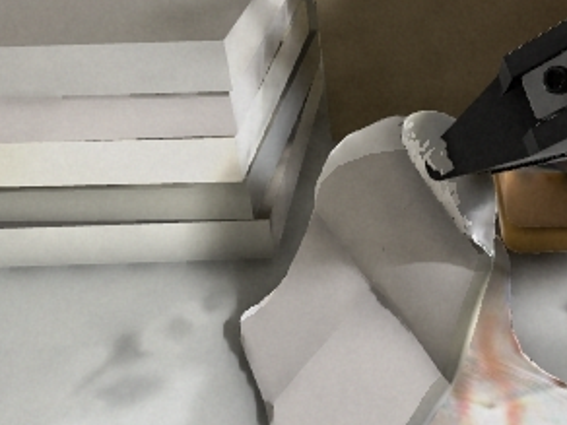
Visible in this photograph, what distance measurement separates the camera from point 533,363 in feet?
0.69

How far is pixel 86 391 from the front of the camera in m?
0.24

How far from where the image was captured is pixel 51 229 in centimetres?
28.5

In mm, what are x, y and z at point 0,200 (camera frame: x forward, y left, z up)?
(286, 100, 6)

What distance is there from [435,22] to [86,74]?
147 mm

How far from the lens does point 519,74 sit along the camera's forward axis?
0.12m

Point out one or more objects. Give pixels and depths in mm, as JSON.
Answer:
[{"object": "crumpled white sheet", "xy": [360, 420], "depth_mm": 183}]

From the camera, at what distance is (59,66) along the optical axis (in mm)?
242

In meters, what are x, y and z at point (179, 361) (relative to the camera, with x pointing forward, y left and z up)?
(0.243, 0.030, -0.046)

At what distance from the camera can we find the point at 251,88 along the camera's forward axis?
0.27 metres

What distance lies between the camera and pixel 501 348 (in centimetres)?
21.7

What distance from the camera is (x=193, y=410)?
8.88 inches

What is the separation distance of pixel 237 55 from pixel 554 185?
0.12 metres
